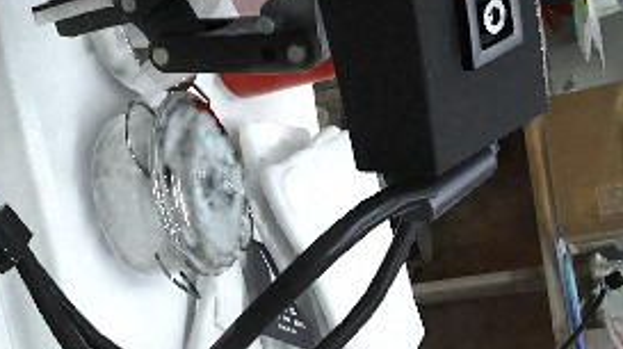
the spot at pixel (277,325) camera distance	0.557 m
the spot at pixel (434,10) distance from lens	0.177 m
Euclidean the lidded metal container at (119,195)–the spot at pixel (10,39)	0.107 m
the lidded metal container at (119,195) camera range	0.459 m
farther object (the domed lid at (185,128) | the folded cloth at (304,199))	the folded cloth
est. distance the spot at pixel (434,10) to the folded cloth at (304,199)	0.403 m
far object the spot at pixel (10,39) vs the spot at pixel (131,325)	the spot at pixel (131,325)
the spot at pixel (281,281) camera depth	0.178 m
